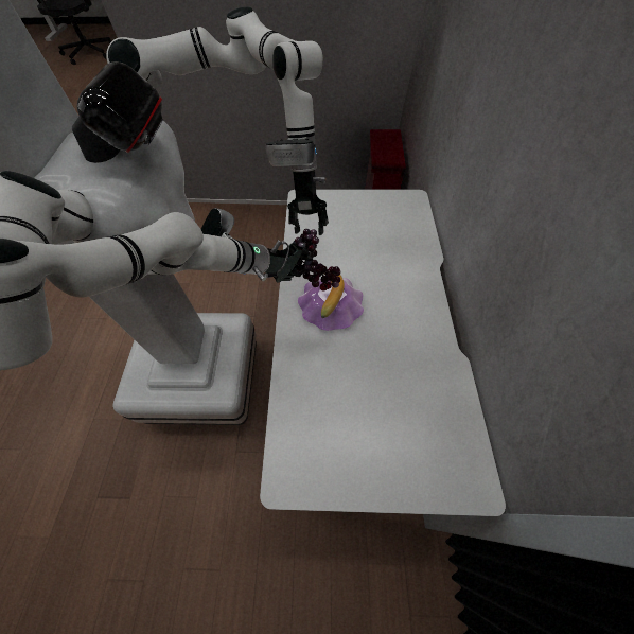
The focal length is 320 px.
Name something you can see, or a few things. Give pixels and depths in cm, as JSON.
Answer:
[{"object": "dark red box", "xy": [384, 147], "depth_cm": 172.9}]

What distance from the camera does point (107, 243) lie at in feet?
1.159

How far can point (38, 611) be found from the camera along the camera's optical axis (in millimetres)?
1251

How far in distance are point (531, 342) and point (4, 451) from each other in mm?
2233

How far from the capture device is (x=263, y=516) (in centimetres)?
141.6

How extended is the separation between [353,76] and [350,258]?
117.1 cm

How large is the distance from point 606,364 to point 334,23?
1808mm

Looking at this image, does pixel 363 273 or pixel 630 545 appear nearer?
pixel 630 545

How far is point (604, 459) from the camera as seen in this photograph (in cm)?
53.8

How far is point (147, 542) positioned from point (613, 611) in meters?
1.523

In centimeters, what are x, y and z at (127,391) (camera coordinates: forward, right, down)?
(136.8, -81.2, 31.9)

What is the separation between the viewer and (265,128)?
1.951 meters

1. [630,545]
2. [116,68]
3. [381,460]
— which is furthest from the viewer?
[381,460]

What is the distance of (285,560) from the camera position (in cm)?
134.0

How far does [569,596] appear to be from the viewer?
2.374 feet

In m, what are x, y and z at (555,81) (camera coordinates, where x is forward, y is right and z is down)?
(0.647, 0.476, -0.473)

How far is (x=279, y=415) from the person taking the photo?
90.8 centimetres

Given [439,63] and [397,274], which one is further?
[439,63]
